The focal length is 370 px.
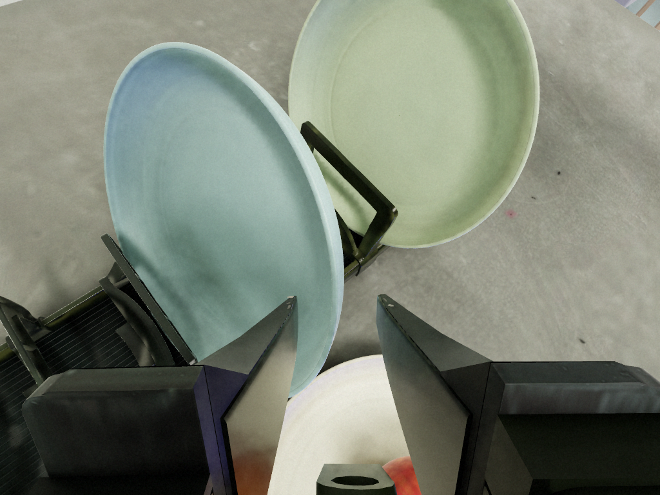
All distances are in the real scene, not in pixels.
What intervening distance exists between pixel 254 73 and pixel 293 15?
114mm

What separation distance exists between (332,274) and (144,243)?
0.187 meters

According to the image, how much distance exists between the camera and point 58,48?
15.03 inches

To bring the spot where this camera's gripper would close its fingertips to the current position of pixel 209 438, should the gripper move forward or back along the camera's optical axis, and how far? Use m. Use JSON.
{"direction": "back", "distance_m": 0.076}

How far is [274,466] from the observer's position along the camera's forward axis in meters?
0.244

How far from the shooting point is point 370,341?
0.296 metres

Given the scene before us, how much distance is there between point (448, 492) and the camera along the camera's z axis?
77 mm

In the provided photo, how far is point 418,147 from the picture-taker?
27.4cm

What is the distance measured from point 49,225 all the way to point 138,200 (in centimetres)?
10.5

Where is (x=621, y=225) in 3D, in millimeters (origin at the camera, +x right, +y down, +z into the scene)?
(302, -23, 379)

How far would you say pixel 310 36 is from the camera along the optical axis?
28.2 centimetres

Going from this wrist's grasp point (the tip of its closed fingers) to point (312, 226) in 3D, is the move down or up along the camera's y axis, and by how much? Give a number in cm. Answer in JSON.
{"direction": "up", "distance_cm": 3.3}

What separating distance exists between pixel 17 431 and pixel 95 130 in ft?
0.839

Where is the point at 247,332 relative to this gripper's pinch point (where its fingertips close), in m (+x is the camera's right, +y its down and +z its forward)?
(-0.026, 0.001, -0.035)

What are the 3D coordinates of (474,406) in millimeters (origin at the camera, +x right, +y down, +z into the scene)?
(26, 29, 66)

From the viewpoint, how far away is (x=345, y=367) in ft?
0.856

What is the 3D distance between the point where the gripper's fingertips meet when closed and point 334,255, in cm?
2.1

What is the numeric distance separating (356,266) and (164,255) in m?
0.148

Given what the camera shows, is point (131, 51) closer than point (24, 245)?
No

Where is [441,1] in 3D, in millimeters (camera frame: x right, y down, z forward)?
(70, -154, 228)

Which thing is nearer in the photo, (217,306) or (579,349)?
(217,306)

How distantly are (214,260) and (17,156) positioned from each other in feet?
0.779

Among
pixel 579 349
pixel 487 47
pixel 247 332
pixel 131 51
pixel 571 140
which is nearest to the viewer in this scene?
pixel 247 332

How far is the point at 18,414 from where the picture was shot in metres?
0.237

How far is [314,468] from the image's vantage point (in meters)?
0.250

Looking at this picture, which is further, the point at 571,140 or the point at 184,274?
the point at 571,140

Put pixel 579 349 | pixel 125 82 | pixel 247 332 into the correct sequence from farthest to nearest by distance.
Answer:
1. pixel 579 349
2. pixel 125 82
3. pixel 247 332
